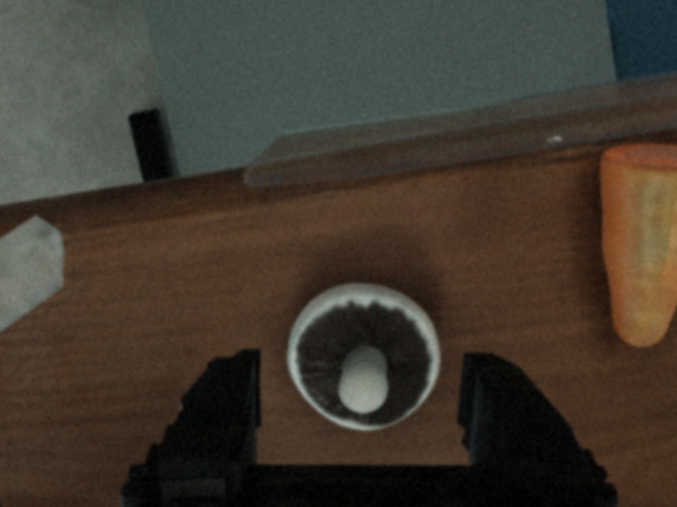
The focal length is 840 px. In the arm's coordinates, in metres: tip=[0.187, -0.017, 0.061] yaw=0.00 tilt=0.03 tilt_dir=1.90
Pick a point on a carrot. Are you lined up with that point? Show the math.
Carrot: at (674, 178)
Where the gripper would land: (362, 341)
Gap right in the image: about 0.081 m
Gap up in the image: about 0.050 m
Image right, in the arm's axes = (cos(yaw), sin(yaw)) = (cos(0.00), sin(0.00)) = (1.000, 0.000)
Image up, in the arm's axes = (-sin(yaw), cos(yaw)) = (0.000, 1.000)
Move = gap right * image right + gap up * image up = 0.081 * (1.000, 0.000) + 0.050 * (0.000, 1.000) = (0.081, 0.050) m
New position = tip + move = (0.187, -0.017) + (0.081, 0.050) = (0.268, 0.033) m
Length of the move = sqrt(0.081^2 + 0.050^2) = 0.095 m
Lined up (within 0.02 m)? 0.095 >= 0.02, so no
